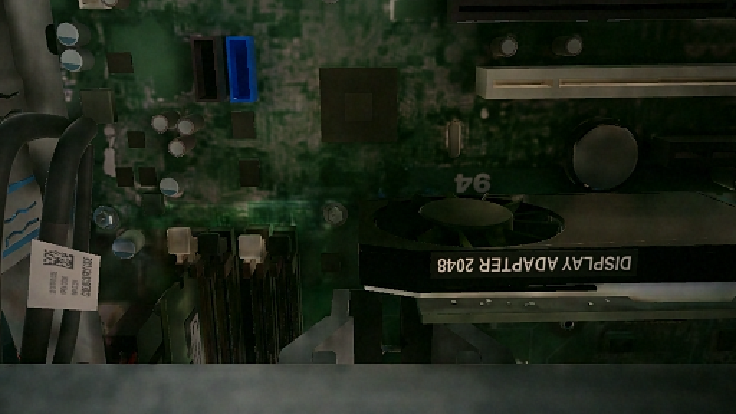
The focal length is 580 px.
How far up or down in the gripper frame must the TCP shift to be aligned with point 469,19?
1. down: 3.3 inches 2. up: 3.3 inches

2

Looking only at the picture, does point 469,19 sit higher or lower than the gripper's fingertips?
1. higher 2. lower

1

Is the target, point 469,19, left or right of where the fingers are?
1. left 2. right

2

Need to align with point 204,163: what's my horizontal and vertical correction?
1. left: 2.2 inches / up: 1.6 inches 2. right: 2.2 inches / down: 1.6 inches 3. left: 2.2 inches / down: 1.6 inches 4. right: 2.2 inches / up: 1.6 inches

1

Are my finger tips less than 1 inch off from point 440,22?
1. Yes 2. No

2

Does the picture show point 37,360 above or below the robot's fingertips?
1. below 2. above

1

